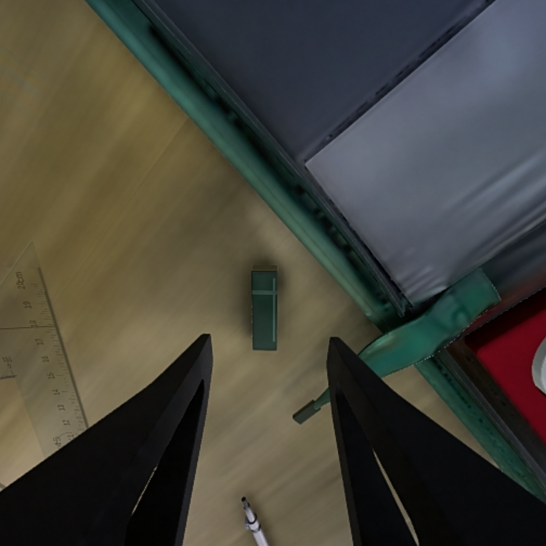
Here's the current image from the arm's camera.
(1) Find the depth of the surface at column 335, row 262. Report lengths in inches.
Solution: 4.7 inches
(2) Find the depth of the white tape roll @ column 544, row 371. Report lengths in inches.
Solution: 5.2 inches
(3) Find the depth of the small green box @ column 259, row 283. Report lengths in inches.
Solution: 5.1 inches
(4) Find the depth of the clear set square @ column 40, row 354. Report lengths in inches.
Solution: 5.9 inches
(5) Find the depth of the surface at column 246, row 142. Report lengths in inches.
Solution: 3.6 inches
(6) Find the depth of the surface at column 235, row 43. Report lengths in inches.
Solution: 3.0 inches
